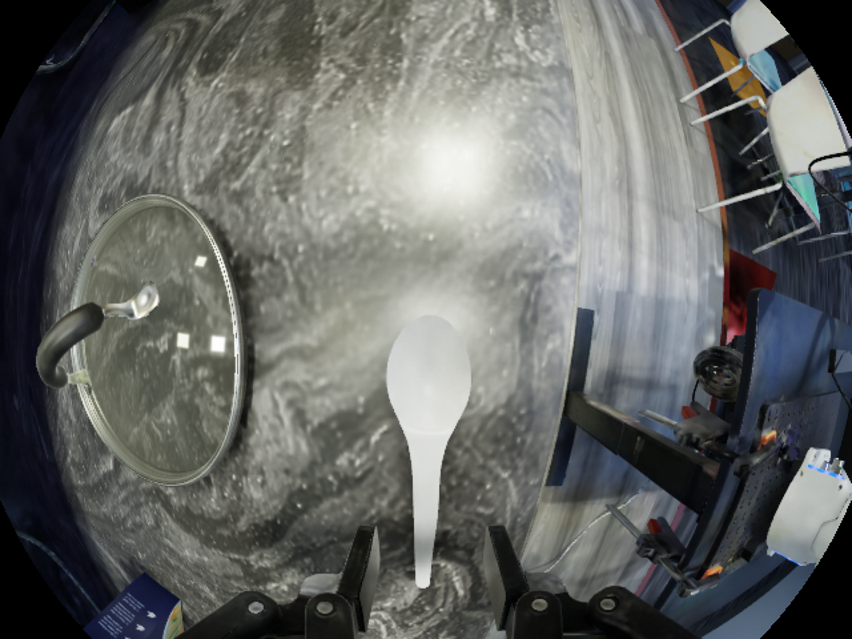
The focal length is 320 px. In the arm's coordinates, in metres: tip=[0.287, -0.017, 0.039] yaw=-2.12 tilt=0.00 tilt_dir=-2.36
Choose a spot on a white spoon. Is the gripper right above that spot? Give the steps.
White spoon: at (439, 366)
Spot straight below the gripper: (429, 507)
Error right in the picture ≈ 0.005 m
Error up in the picture ≈ 0.065 m
Picture right, in the arm's axes = (cos(yaw), sin(yaw)) = (cos(-2.12), sin(-2.12)) = (-0.522, -0.853)
Picture up, in the arm's axes = (-sin(yaw), cos(yaw)) = (0.853, -0.522)
Move = error right · picture right + error up · picture up = 0.005 · (-0.522, -0.853) + 0.065 · (0.853, -0.522) = (0.053, -0.038) m
Target = tip + move = (0.287, -0.017) + (0.053, -0.038) = (0.340, -0.055) m
Distance to move = √(0.053² + (-0.038)²) = 0.065 m
Lined up (within 0.02 m)? 0.065 ≥ 0.02, so no
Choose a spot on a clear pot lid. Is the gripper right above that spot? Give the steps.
Clear pot lid: at (177, 336)
Spot straight below the gripper: (429, 507)
Error right in the picture ≈ -0.111 m
Error up in the picture ≈ 0.078 m
Picture right, in the arm's axes = (cos(yaw), sin(yaw)) = (cos(-2.12), sin(-2.12)) = (-0.522, -0.853)
Picture up, in the arm's axes = (-sin(yaw), cos(yaw)) = (0.853, -0.522)
Move = error right · picture right + error up · picture up = -0.111 · (-0.522, -0.853) + 0.078 · (0.853, -0.522) = (0.124, 0.054) m
Target = tip + move = (0.287, -0.017) + (0.124, 0.054) = (0.411, 0.037) m
Distance to move = √(0.124² + 0.054²) = 0.135 m
Lined up (within 0.02 m)? 0.135 ≥ 0.02, so no
